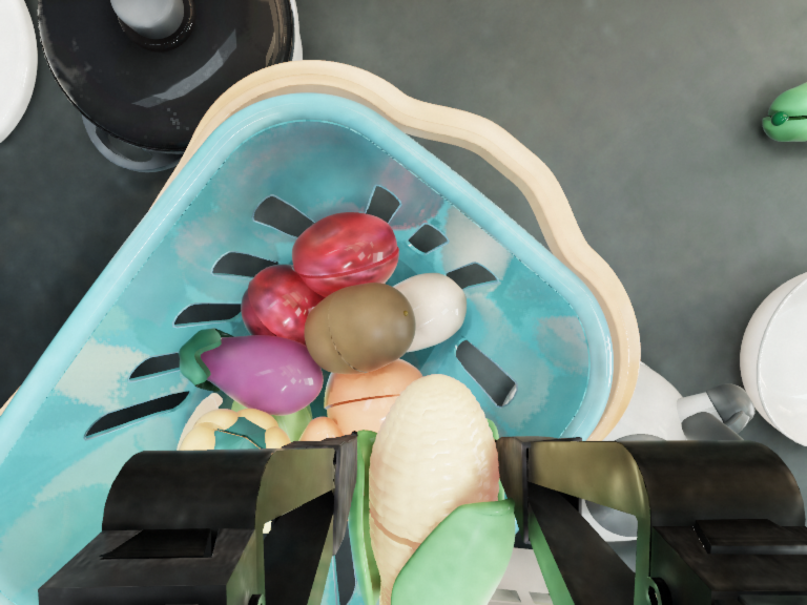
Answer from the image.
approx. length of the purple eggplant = 0.075 metres
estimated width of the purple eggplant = 0.036 metres
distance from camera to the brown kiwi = 0.220 metres
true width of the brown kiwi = 0.058 metres
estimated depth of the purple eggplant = 0.237 metres
